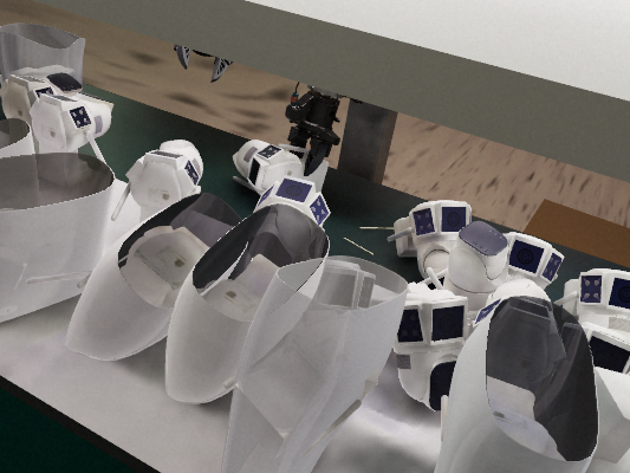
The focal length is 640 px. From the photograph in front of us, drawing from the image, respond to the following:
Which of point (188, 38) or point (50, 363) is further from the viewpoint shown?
point (50, 363)

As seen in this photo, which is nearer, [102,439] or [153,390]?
[102,439]

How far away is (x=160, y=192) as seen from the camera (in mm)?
1035

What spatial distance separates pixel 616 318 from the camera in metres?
0.990

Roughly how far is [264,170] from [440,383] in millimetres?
597

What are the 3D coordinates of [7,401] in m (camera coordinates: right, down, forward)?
(-0.390, 0.209, 0.802)

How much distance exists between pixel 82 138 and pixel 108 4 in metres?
0.816

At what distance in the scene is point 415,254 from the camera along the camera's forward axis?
124.0cm

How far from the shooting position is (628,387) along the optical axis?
0.715 meters

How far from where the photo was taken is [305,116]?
4.144 ft

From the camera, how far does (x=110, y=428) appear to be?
2.500 feet

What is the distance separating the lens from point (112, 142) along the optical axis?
1492 millimetres

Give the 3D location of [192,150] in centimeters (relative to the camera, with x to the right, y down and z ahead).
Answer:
(-21.5, -15.0, 111.3)

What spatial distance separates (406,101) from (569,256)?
3.581ft

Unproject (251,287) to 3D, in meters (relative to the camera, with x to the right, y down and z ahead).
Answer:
(-0.080, 0.064, 0.796)

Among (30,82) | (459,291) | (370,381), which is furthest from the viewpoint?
(30,82)

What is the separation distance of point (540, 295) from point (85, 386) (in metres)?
0.612

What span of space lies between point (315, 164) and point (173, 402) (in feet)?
2.091

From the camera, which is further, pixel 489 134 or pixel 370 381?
pixel 370 381

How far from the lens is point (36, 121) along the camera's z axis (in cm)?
118.5

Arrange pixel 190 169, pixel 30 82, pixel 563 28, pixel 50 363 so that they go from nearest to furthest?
pixel 563 28, pixel 50 363, pixel 190 169, pixel 30 82

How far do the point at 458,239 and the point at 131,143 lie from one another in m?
0.872

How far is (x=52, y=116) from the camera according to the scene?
116.4 centimetres
